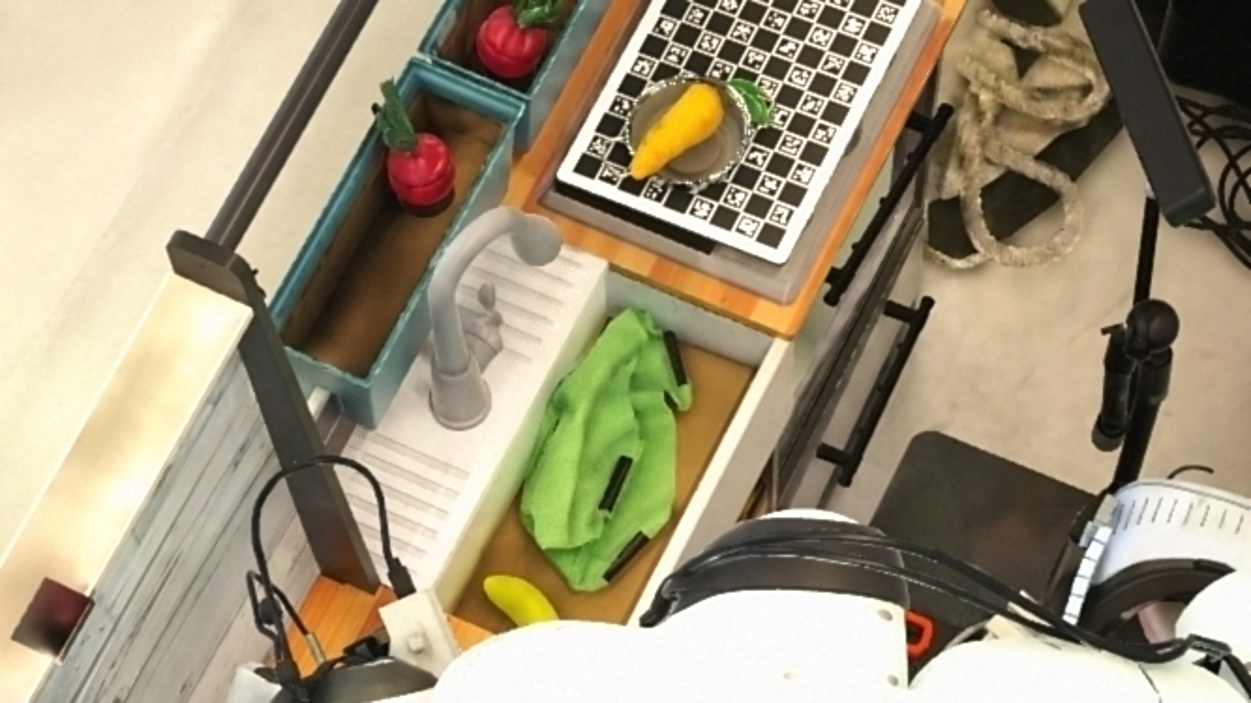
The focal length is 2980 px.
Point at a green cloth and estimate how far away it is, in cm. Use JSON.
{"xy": [617, 417], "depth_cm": 242.5}
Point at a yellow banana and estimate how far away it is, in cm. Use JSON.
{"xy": [514, 593], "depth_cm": 236.9}
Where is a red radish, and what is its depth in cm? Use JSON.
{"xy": [432, 175], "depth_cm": 224.7}
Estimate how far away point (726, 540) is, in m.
1.486
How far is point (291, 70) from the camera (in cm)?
312.9
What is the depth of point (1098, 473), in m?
2.918
